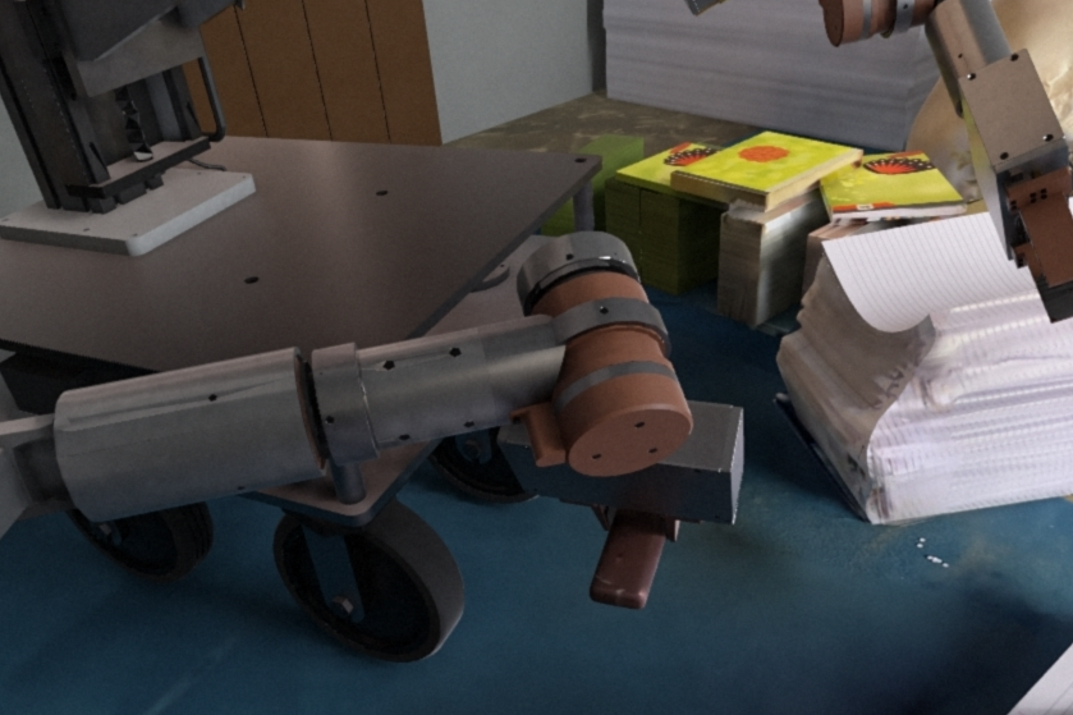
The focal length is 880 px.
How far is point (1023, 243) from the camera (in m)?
0.674
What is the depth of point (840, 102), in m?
1.892
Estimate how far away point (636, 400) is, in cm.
35.0
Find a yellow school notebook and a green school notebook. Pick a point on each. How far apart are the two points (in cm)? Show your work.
Yellow school notebook: pixel (761, 172), depth ≈ 126.6 cm
Green school notebook: pixel (863, 196), depth ≈ 122.4 cm
Offset in the image plane ≈ 13.8 cm
Depth offset = 126.6 - 122.4 = 4.2 cm
Total distance = √(offset in the image plane² + depth offset²) = √(13.8² + 4.2²) = 14.4 cm
